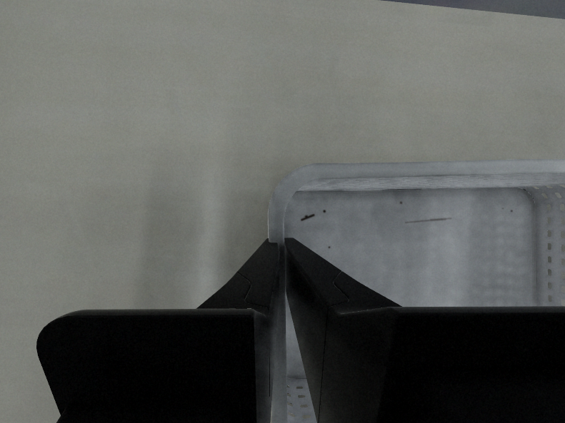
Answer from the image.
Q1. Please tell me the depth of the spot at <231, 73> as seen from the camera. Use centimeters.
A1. 21.4 cm.

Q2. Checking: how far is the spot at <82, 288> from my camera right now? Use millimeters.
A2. 179 mm.

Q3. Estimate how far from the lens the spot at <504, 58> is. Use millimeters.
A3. 264 mm.

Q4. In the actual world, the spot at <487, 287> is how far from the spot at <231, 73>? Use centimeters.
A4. 25.6 cm.

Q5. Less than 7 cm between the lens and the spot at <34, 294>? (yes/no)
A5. No.

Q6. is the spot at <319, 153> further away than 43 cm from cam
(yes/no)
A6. No.

